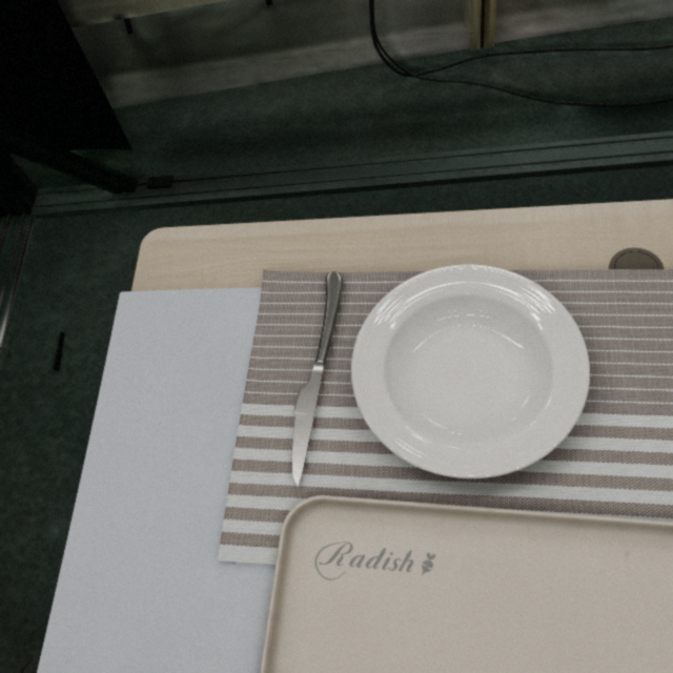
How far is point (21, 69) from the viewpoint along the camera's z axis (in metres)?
1.566

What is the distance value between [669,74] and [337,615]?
1533 mm

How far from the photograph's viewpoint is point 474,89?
1682mm

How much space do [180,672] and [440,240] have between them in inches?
19.34

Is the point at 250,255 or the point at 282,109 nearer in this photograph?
the point at 250,255

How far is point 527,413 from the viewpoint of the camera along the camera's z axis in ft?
2.029

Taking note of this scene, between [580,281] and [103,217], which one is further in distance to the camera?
[103,217]

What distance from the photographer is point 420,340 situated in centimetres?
67.4

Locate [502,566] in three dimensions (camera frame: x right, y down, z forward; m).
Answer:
(0.137, 0.190, 0.576)

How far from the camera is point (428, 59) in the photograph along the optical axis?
1.752m

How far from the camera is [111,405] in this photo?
71.0cm

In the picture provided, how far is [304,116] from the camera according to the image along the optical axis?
173.4 centimetres

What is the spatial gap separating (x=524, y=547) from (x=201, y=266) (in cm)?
45.8

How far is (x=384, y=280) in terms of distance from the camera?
72.3cm

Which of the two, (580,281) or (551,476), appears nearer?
(551,476)

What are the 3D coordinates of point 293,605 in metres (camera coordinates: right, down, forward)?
(-0.036, 0.227, 0.589)

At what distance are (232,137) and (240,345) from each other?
1153mm
